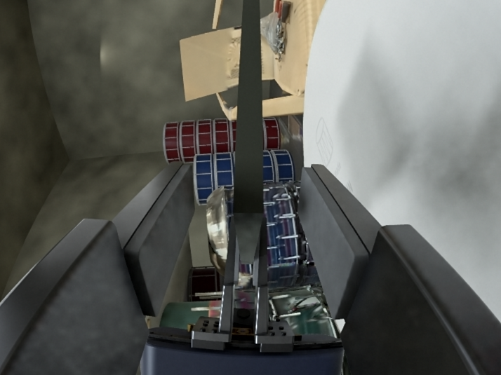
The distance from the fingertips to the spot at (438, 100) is 16.6cm.
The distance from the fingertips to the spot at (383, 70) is 21.7cm.
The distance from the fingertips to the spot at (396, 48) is 20.7cm.
